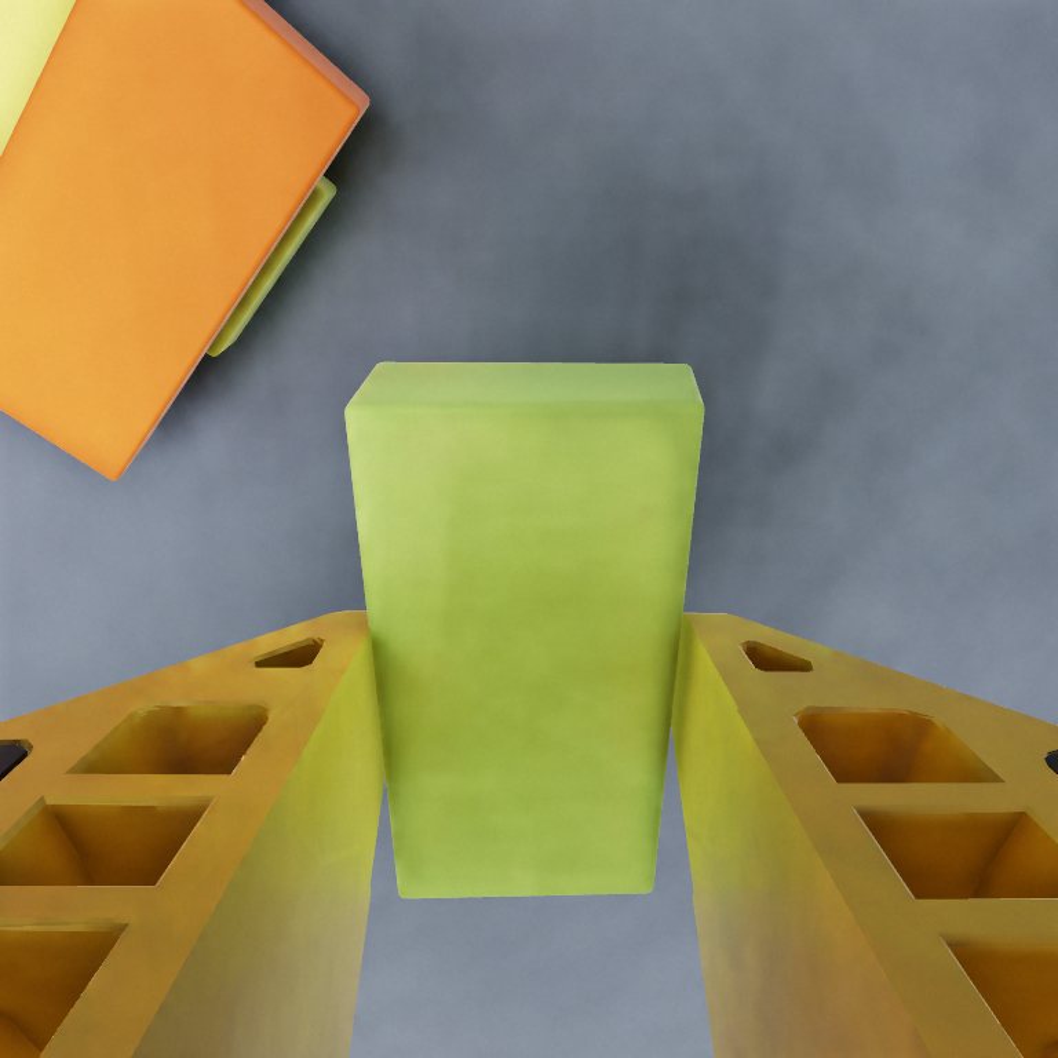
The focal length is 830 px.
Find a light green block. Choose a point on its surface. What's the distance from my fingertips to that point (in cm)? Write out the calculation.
Where the fingertips would meet: at (527, 646), depth ≈ 8.9 cm
Light green block: at (491, 656), depth ≈ 8.2 cm
Ahead = object depth - fingertip depth = 8.2 - 8.9 = -0.7 cm
Right of the fingertips ≈ -0.4 cm
Down from the fingertips ≈ 0.0 cm
Straight-line distance = sqrt(ahead^2 + right^2 + down^2) = sqrt((-0.7)^2 + (-0.4)^2 + 0.0^2) = 0.8 cm
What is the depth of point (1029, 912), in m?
0.044
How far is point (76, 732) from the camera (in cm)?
6.2
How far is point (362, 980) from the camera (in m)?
0.209
